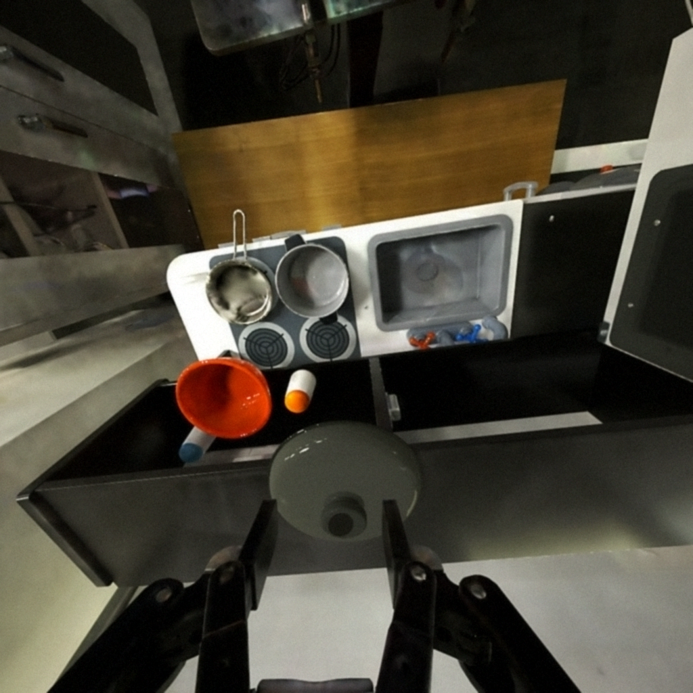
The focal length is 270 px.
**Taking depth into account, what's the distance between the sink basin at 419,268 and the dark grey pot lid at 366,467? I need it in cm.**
roughly 48.2 centimetres

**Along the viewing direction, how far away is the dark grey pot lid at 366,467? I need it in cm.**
That's 18.4 centimetres.

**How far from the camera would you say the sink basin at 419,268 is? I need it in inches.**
It's 22.5 inches away.

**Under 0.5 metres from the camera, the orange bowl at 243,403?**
yes

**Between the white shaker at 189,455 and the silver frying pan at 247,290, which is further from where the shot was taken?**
Looks like the silver frying pan.

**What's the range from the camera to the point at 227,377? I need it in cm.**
Looks like 36.0 centimetres.

